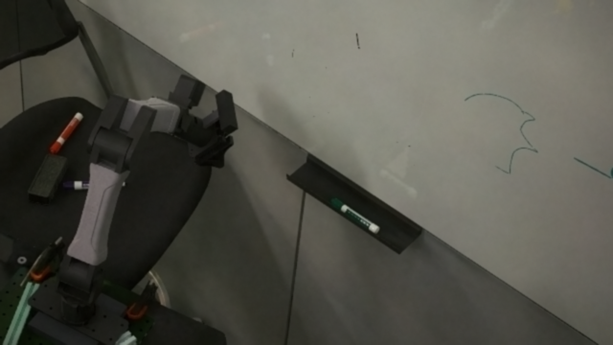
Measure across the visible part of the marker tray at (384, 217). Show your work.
Real size ~ 30.5 cm
Edge pixels: (299, 167), (412, 242)
Apparent size = sqrt((412 - 299)**2 + (242 - 167)**2) = 136 px
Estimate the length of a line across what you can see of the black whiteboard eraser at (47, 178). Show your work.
Real size ~ 5.3 cm
Edge pixels: (36, 173), (58, 184)
Apparent size = sqrt((58 - 36)**2 + (184 - 173)**2) = 25 px
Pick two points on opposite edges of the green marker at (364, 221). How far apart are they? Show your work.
Real size ~ 9.3 cm
Edge pixels: (342, 206), (378, 231)
Apparent size = sqrt((378 - 342)**2 + (231 - 206)**2) = 44 px
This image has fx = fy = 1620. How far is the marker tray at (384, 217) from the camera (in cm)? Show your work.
Depth = focal length * real size / apparent size = 1620 * 30.5 / 136 = 363.3 cm
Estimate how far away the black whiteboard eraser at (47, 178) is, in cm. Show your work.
Depth = focal length * real size / apparent size = 1620 * 5.3 / 25 = 343.4 cm
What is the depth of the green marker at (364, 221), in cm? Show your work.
Depth = focal length * real size / apparent size = 1620 * 9.3 / 44 = 342.4 cm
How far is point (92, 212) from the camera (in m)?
3.06
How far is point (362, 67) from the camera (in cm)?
325.4
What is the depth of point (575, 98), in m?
2.91
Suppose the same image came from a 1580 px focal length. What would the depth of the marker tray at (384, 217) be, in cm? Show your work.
Depth = focal length * real size / apparent size = 1580 * 30.5 / 136 = 354.3 cm
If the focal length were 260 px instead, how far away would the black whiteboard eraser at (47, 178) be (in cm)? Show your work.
Depth = focal length * real size / apparent size = 260 * 5.3 / 25 = 55.1 cm
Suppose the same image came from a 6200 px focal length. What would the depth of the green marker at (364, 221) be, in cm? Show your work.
Depth = focal length * real size / apparent size = 6200 * 9.3 / 44 = 1310.5 cm
